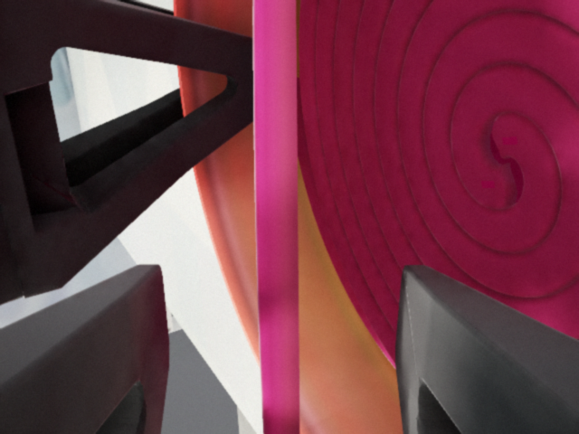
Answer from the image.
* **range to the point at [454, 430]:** 0.07 m.
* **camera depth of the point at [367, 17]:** 0.13 m.
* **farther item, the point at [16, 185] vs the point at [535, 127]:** The point at [16, 185].
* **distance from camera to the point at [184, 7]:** 0.17 m.
